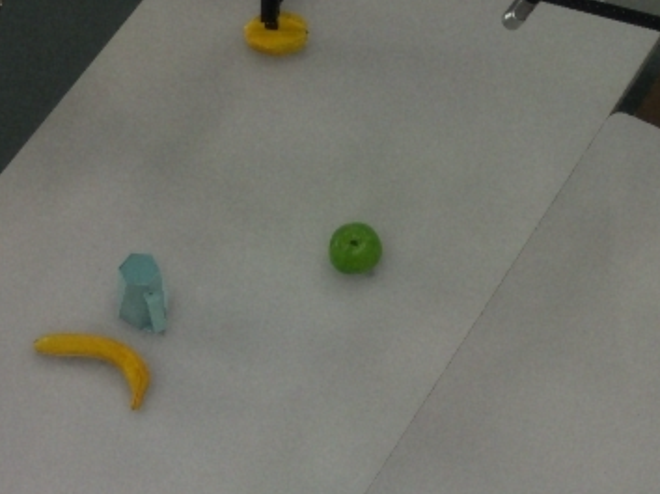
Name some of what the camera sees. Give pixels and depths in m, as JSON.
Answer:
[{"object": "light blue mug", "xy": [138, 273], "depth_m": 3.613}, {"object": "yellow star fruit", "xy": [288, 40], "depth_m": 3.948}, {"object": "green fruit", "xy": [357, 245], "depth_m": 3.684}, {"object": "yellow banana", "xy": [77, 347], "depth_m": 3.623}]

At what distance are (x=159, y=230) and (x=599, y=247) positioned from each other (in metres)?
0.699

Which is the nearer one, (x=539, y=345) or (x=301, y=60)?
(x=539, y=345)

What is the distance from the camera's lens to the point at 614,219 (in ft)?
12.459

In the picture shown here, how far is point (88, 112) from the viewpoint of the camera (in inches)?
154.41

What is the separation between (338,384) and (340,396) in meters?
0.020

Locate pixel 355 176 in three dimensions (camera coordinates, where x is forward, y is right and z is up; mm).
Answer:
(3847, 41, 115)

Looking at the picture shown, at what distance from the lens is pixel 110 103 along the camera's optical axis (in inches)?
154.86

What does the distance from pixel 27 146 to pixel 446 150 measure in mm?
686

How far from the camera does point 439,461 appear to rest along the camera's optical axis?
3544 mm

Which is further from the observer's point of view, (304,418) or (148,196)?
(148,196)

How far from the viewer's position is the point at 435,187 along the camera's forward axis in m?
3.834

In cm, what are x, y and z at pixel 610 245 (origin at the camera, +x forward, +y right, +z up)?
(376.9, 44.4, 0.3)

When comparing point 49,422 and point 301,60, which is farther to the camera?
point 301,60

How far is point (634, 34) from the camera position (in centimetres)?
401.8

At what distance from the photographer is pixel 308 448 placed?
3556mm

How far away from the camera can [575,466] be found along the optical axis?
3.540m

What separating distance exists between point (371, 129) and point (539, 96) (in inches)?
11.32
